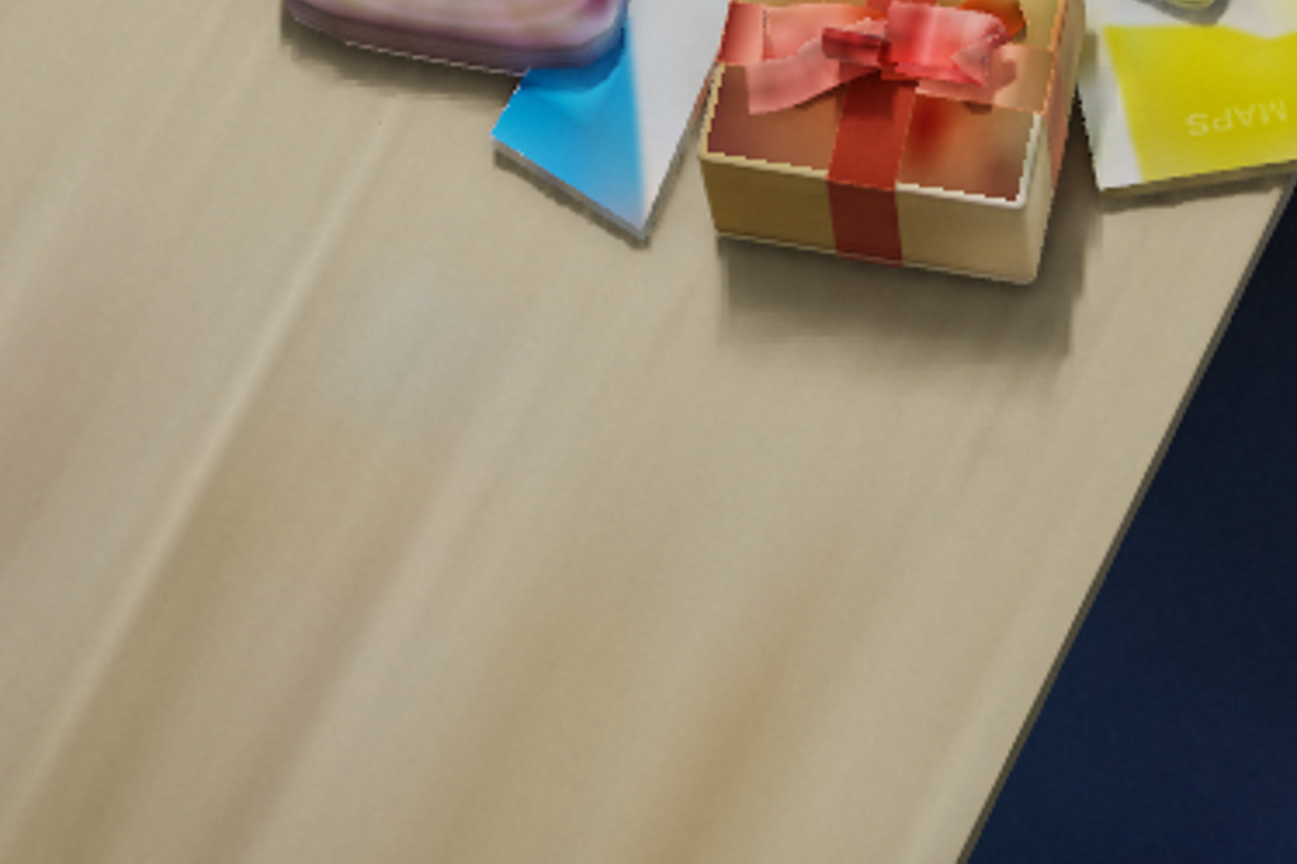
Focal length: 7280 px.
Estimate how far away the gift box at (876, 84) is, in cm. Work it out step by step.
Actual span ≈ 21.5 cm
Endpoints: (718, 55), (1067, 120)
Span in the image = √((1067 - 718)² + (120 - 55)²) = 355 px
Depth = focal length × actual span / span in the image = 7280 × 21.5 / 355 = 440.9 cm
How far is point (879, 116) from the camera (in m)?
4.33
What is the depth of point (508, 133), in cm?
445.0
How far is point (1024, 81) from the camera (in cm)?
432.9
